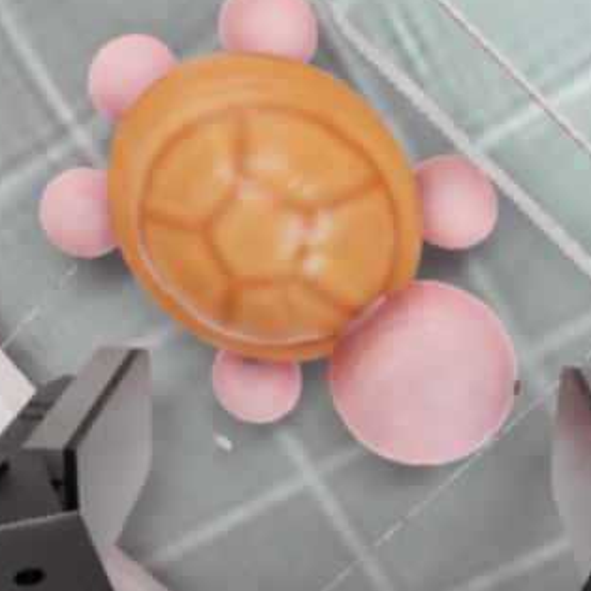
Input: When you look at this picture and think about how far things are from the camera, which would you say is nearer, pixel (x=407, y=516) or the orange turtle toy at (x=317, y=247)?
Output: orange turtle toy at (x=317, y=247)
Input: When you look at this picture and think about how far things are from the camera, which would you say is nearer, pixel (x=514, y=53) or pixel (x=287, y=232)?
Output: pixel (x=287, y=232)
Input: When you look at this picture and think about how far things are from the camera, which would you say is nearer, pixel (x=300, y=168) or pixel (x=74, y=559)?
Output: pixel (x=74, y=559)
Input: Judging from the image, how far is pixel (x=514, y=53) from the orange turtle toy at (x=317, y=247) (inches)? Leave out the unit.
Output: 2.1
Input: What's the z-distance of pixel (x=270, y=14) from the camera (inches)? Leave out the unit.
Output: 5.7
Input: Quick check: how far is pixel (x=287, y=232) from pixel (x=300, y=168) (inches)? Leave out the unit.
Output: 0.4
